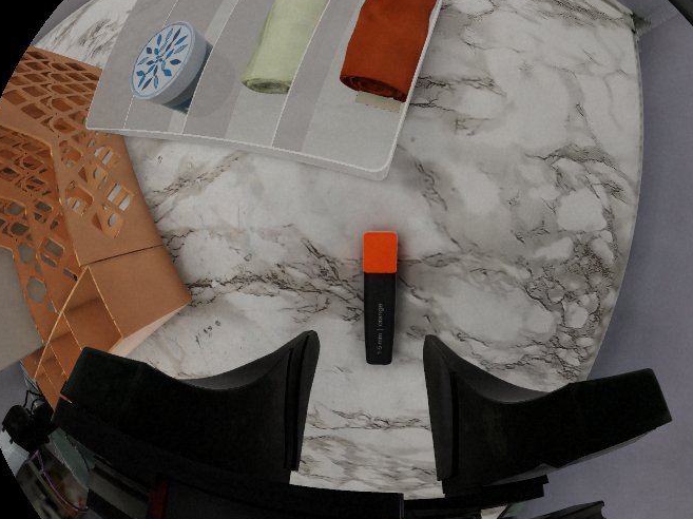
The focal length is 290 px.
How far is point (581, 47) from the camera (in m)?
0.170
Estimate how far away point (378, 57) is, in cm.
14.9
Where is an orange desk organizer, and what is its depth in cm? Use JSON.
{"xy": [129, 307], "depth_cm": 15.4}
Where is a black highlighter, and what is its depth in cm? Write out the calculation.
Pixel: (380, 347)
Edge pixels: (364, 318), (395, 318)
Size in the image = 395 - 364 = 31 px
Actual size: about 2.3 cm
Distance = focal length * actual size / size in the image = 290 * 2.3 / 31 = 21.5 cm
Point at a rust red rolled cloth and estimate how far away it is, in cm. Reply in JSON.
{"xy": [377, 71], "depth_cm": 15.3}
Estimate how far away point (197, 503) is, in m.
0.021
